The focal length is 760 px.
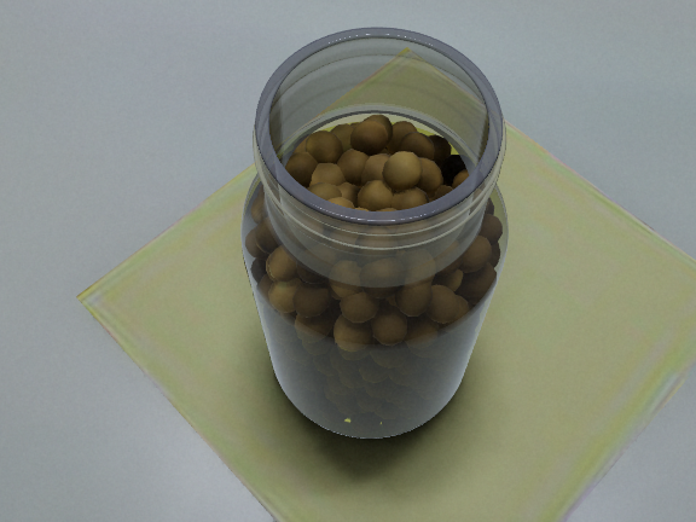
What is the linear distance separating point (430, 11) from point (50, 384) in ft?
0.510

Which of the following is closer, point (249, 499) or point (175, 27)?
point (249, 499)

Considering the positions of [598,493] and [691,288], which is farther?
[691,288]

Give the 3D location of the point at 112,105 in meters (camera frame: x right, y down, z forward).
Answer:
(-0.068, -0.045, 0.222)

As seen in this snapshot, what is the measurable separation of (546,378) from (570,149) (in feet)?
0.229

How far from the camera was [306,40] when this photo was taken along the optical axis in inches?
9.20

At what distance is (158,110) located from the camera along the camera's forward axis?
0.221 meters

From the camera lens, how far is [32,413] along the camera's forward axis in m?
0.179

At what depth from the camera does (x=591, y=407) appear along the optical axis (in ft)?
0.580

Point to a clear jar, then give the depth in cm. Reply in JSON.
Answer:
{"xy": [393, 342], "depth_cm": 12.2}

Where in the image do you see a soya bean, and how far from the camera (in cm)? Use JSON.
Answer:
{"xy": [353, 161], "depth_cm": 13.0}

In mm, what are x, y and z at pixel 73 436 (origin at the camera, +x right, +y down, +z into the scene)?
(-63, 40, 176)

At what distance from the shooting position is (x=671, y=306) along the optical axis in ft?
0.620

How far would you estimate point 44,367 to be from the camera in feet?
0.604

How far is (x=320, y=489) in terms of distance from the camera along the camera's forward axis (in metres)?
0.169

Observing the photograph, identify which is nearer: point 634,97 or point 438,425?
point 438,425

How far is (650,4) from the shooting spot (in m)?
0.240

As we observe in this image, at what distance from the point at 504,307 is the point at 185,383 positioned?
8.0 cm

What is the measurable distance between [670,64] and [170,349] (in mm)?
167
